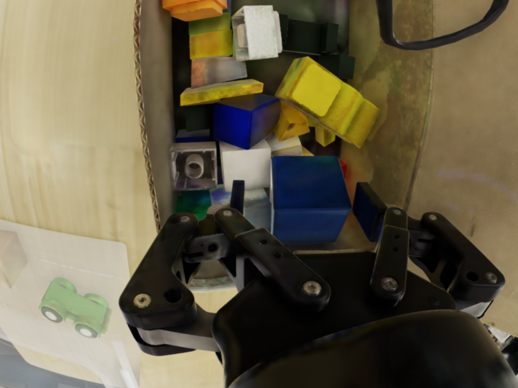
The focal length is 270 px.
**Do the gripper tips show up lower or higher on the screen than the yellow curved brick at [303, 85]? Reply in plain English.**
In the frame, the gripper tips appear lower than the yellow curved brick at [303, 85].

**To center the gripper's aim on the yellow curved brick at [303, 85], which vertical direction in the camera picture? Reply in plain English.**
The gripper should go up.

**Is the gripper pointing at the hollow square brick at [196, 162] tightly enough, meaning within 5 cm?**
nope

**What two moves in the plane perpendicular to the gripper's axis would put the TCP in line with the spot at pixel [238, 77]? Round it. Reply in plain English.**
That's 4 cm left and 7 cm up.

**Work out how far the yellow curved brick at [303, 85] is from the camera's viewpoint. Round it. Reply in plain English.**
I'd say 16 cm.

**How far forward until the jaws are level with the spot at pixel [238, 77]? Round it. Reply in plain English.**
4 cm along the approach axis.

